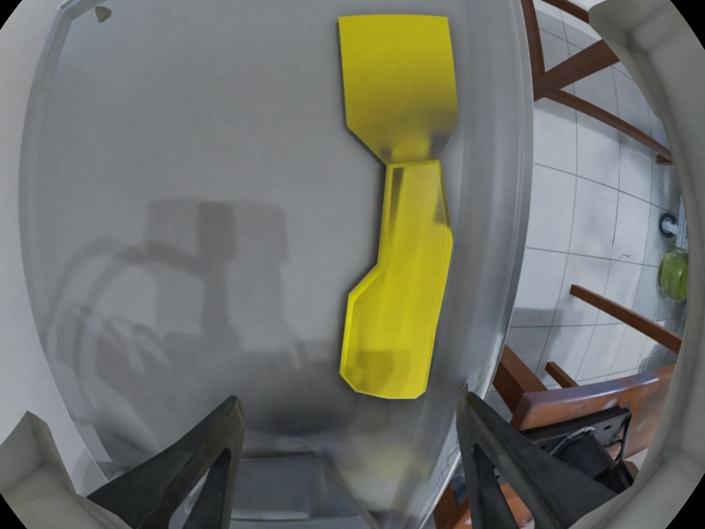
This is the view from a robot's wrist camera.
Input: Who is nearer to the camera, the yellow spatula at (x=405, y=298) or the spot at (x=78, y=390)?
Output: The yellow spatula at (x=405, y=298)
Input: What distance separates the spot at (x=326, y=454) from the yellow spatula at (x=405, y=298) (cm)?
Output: Around 12.9 centimeters
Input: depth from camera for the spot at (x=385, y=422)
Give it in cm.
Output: Around 16.1 centimeters
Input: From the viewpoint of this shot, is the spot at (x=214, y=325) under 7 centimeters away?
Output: No
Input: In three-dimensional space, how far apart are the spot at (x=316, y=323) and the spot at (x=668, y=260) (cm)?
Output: Around 176.0 centimeters
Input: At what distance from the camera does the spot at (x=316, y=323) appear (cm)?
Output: Around 14.6 centimeters
